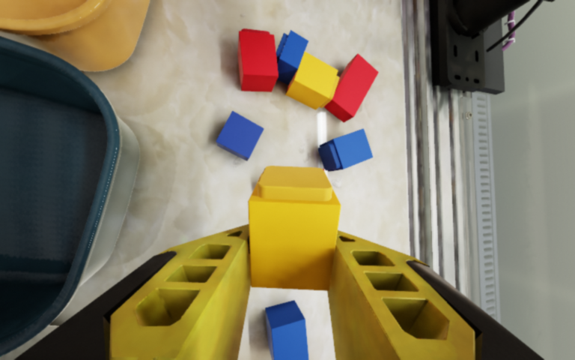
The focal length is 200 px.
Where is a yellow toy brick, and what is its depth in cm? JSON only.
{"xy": [311, 218], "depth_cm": 6.9}
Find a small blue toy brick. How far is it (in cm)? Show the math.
Position in the image: (237, 131)
Edges: (230, 153), (247, 119)
Span in pixels = √((247 - 230)² + (153 - 119)²) = 38 px
Real span ≈ 3.5 cm
Depth = focal length × real span / span in pixels = 200 × 3.5 / 38 = 18.4 cm
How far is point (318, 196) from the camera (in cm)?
6.8
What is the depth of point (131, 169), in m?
0.15
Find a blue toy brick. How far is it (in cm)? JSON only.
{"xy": [290, 334], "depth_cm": 17.6}
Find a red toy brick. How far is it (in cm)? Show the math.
Position in the image: (361, 71)
Edges: (335, 116), (366, 61)
Span in pixels = √((366 - 335)² + (116 - 61)²) = 63 px
Real span ≈ 6.8 cm
Depth = focal length × real span / span in pixels = 200 × 6.8 / 63 = 21.6 cm
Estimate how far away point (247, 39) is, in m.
0.17
